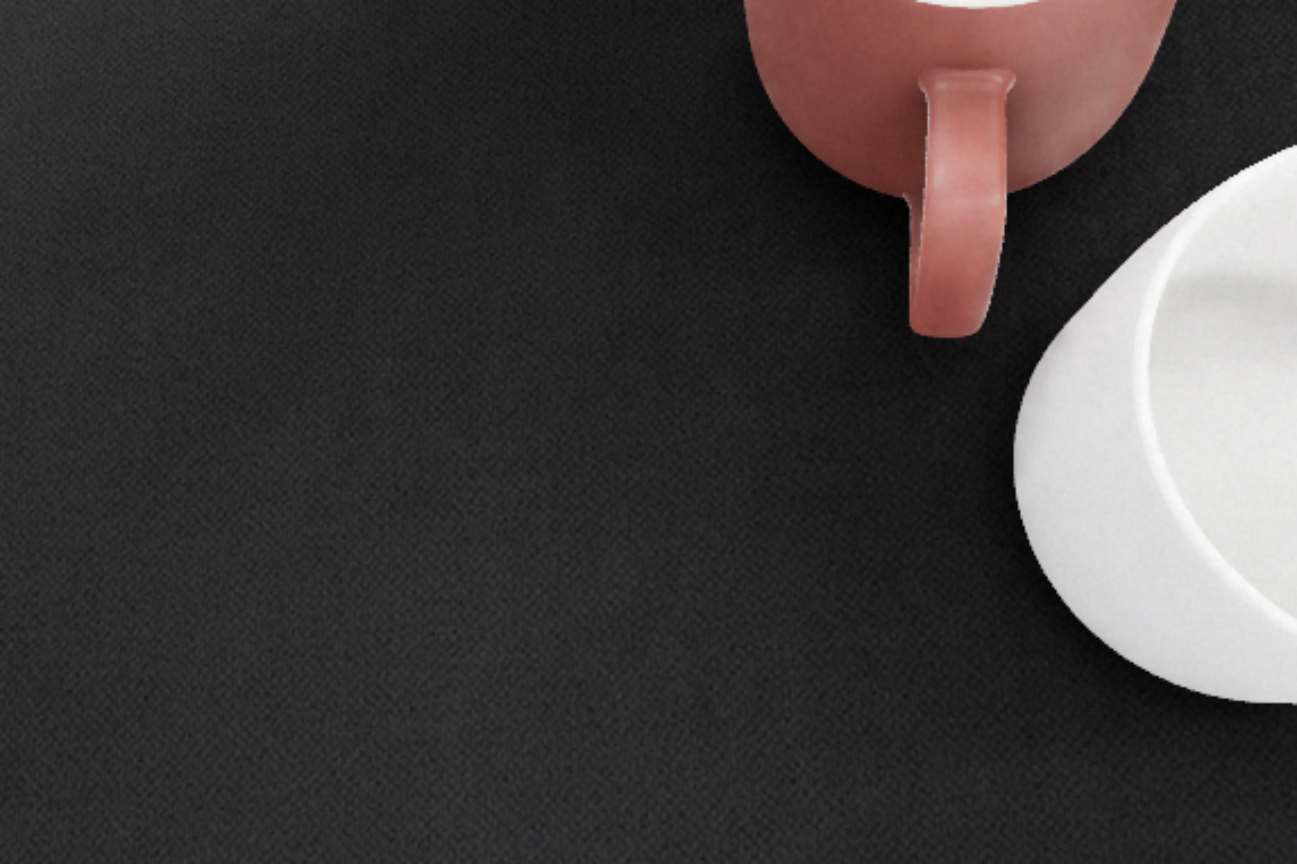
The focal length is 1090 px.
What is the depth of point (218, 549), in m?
0.262
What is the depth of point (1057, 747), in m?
0.231
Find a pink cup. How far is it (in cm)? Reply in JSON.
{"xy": [885, 26], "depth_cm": 19.0}
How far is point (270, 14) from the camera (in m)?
0.299
